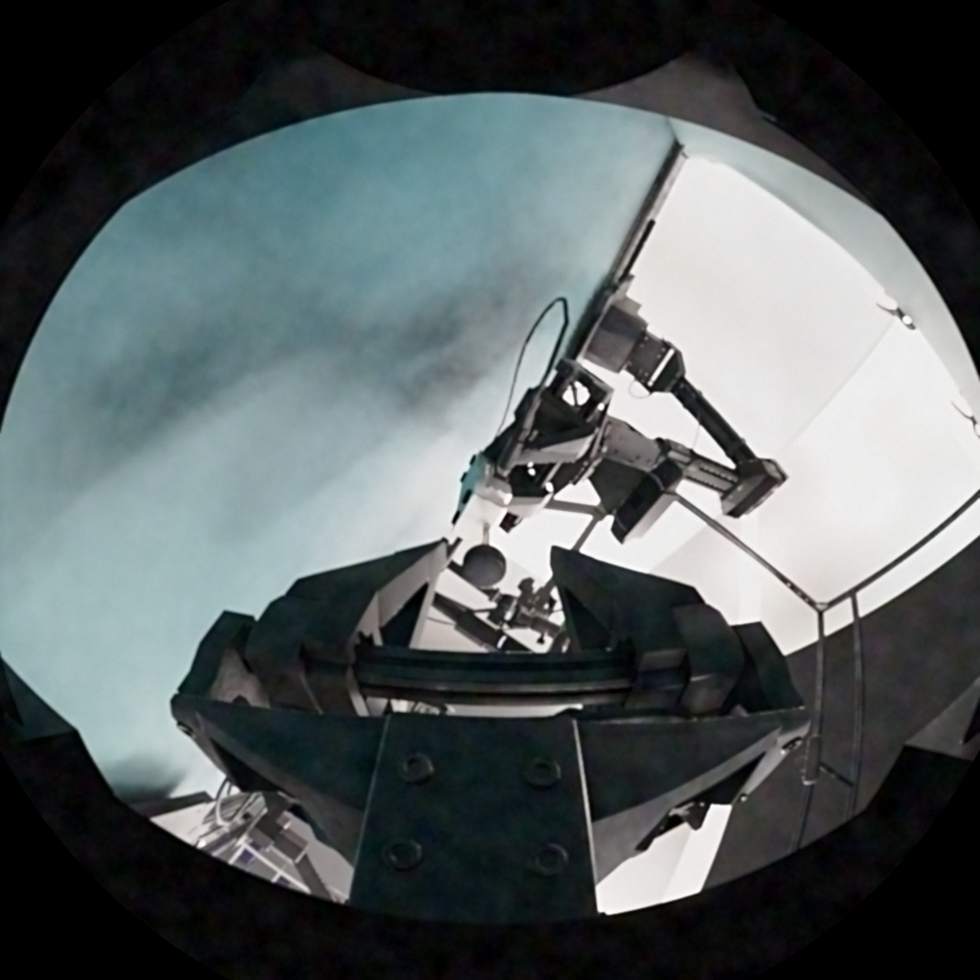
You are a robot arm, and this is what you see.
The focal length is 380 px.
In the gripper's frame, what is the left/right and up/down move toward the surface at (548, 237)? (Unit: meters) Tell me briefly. Go 0.038m right and 0.163m up.
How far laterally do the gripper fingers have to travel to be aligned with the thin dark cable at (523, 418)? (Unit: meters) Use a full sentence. The TCP must translate sideways to align with the thin dark cable at (523, 418), by 0.014m right.
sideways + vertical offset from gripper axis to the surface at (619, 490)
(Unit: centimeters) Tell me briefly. It's 11.0cm right and 4.9cm down.
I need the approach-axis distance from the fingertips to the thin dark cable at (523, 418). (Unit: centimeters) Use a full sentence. In the gripper's forward direction, the gap from the tips to the thin dark cable at (523, 418) measures 6.8cm.
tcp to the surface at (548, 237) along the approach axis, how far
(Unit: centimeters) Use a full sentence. Ignoring sideways offset, the surface at (548, 237) is ahead of the fingertips along the tool axis by 17.3cm.
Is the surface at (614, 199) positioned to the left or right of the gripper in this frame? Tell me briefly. Measured against the claw, the surface at (614, 199) lies right.
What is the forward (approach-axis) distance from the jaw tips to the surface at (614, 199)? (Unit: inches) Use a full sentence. The along-axis distance from the fingertips to the surface at (614, 199) works out to 11.6in.
